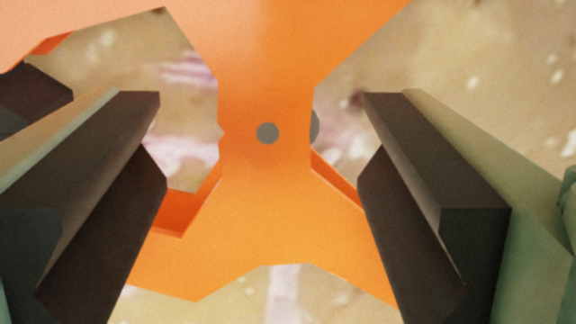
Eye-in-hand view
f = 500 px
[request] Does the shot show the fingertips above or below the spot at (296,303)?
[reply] Above
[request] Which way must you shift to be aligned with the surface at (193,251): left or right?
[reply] Left
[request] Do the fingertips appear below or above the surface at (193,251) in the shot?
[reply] Above
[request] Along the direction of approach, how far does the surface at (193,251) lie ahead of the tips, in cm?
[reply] 0.8cm
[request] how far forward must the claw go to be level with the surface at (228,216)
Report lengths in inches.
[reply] 0.3in
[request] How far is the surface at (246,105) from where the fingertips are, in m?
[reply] 0.010m
